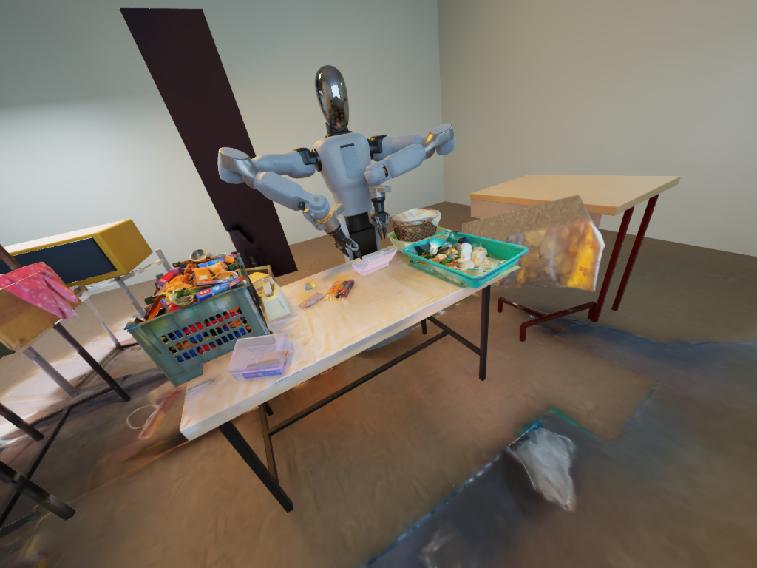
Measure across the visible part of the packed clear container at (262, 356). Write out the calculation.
Physical size ≈ 12.0 cm
Opposite edges: (258, 336), (262, 377)
Size in pixels = √((262 − 258)² + (377 − 336)²) = 41 px
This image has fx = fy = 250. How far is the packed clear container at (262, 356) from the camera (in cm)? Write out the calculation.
Distance from the camera = focal length × physical size ÷ size in pixels = 250 × 12.0 ÷ 41 = 73.2 cm
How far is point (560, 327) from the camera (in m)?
1.65
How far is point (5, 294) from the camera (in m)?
0.86
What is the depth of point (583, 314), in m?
1.72
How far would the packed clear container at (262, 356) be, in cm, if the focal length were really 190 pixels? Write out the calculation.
Distance from the camera = focal length × physical size ÷ size in pixels = 190 × 12.0 ÷ 41 = 55.6 cm
